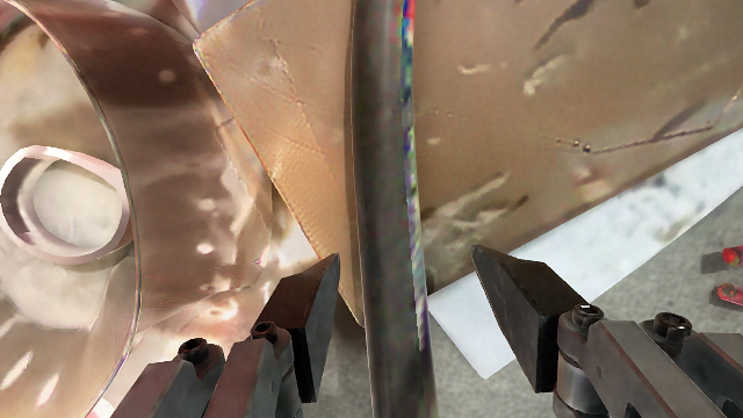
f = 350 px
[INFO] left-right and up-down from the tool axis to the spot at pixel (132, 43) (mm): 169 to the left / 96 up
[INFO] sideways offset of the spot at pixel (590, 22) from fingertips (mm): 85 to the right
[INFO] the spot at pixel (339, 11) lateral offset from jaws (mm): 29 to the left
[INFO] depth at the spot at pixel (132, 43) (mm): 227
